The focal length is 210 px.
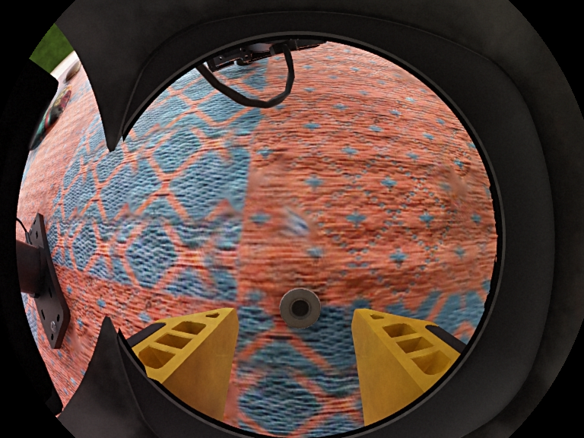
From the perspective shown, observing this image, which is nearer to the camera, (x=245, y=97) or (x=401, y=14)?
(x=401, y=14)

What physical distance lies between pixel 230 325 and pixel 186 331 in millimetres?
21

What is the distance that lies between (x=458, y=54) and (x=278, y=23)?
0.017 m

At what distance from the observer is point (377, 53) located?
0.012 m

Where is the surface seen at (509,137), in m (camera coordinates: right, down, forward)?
(0.019, -0.007, 0.010)

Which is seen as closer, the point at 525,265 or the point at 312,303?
the point at 525,265

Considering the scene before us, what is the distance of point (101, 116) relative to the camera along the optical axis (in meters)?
0.009

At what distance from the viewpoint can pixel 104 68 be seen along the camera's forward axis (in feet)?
0.027

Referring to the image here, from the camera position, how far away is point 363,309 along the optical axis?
86 mm

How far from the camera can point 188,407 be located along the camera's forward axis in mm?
10

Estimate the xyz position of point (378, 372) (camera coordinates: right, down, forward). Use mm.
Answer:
(30, 53, 56)

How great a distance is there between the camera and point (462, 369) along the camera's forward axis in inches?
0.35

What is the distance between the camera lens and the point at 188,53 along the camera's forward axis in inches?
0.46

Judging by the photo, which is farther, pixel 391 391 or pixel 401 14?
pixel 391 391

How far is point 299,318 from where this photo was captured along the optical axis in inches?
4.41

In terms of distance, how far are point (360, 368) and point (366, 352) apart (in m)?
0.013

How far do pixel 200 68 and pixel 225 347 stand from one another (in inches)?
4.29

